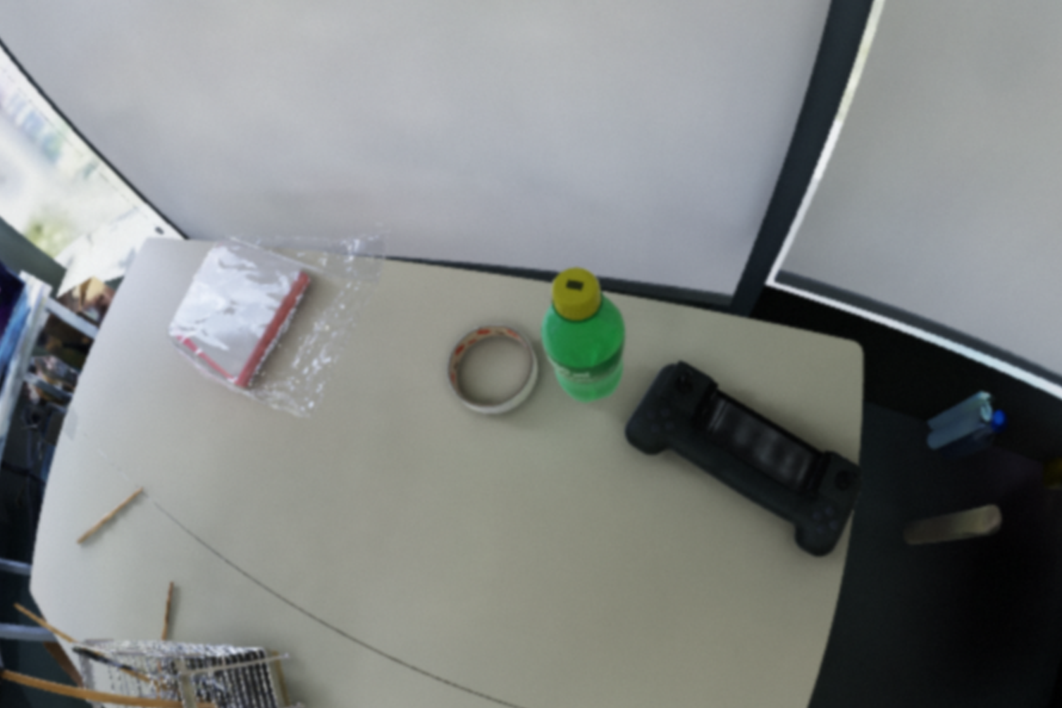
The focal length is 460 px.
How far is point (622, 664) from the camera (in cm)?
31.8
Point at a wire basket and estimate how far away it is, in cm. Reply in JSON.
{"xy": [276, 701], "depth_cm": 29.3}
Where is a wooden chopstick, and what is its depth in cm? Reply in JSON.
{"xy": [174, 703], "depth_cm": 19.6}
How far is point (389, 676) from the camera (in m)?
0.331
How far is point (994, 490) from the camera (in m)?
0.899
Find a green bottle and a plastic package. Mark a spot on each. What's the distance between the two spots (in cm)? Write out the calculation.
Green bottle: pixel (601, 350), depth ≈ 31.0 cm
Plastic package: pixel (277, 295), depth ≈ 48.7 cm
Offset across the image ≈ 37.0 cm
Depth offset = 48.7 - 31.0 = 17.7 cm
Straight-line distance = sqrt(offset across the image^2 + depth offset^2) = sqrt(37.0^2 + 17.7^2) = 41.0 cm
